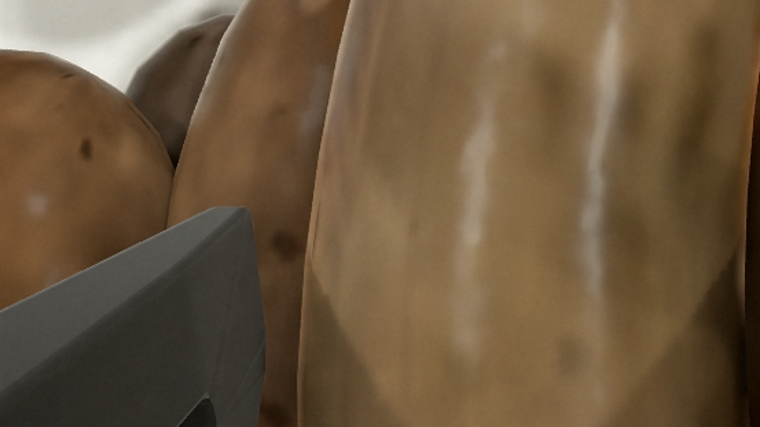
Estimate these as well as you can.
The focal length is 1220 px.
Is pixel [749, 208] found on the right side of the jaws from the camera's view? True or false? True.
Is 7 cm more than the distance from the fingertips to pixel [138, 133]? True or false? True.
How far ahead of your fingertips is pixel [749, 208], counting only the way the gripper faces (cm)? 1.0
